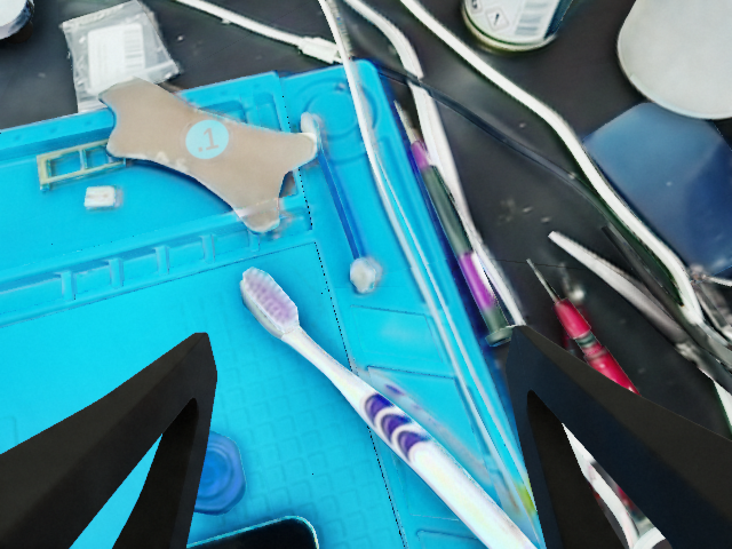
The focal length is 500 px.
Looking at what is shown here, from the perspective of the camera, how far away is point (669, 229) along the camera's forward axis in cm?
21.7

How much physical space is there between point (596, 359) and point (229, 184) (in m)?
0.161

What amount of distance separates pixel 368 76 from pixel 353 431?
0.160 meters

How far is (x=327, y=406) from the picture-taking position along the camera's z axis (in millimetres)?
190

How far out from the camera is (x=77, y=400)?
187 millimetres

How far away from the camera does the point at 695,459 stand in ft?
0.202

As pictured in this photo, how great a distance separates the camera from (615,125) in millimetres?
233

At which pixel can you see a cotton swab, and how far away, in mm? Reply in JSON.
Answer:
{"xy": [366, 275], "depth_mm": 194}

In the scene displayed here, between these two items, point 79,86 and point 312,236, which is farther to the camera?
point 79,86

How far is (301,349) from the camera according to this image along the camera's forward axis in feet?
0.618

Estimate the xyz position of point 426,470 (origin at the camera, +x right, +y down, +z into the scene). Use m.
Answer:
(0.021, 0.067, 0.171)

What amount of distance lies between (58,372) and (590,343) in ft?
0.667

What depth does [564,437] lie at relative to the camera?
0.334ft

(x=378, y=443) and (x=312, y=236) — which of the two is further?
(x=312, y=236)

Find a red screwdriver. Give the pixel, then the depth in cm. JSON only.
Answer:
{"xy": [599, 355], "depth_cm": 18.9}

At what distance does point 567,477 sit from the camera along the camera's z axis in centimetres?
9.7

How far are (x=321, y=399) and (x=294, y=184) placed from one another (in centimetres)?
9.2

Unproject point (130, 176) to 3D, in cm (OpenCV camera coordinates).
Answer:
(-10.2, -4.2, 21.6)

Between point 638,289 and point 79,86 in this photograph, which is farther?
point 79,86

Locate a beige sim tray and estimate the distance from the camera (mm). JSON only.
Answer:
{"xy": [44, 176], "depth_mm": 211}
